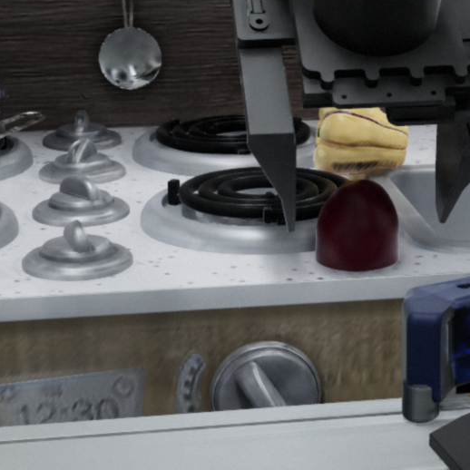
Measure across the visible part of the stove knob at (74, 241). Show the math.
Real size ≈ 3.2 cm
Edges: (46, 241), (110, 241)
Size in the image = 110 − 46 = 64 px
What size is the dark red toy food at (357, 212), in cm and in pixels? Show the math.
Real size ≈ 4.5 cm
Edges: (357, 179), (357, 271)
Size in the image = 271 − 179 = 92 px
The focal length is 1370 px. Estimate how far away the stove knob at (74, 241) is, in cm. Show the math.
Distance from the camera = focal length × real size ÷ size in the image = 1370 × 3.2 ÷ 64 = 68.5 cm
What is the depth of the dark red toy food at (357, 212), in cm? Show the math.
Distance from the camera = focal length × real size ÷ size in the image = 1370 × 4.5 ÷ 92 = 67.0 cm
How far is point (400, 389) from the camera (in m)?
0.680
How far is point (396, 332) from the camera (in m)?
0.672
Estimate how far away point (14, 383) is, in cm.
64.5
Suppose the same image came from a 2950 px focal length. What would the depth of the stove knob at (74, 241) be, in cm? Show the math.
Distance from the camera = focal length × real size ÷ size in the image = 2950 × 3.2 ÷ 64 = 147.5 cm
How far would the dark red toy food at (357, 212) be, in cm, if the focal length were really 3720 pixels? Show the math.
Distance from the camera = focal length × real size ÷ size in the image = 3720 × 4.5 ÷ 92 = 182.0 cm
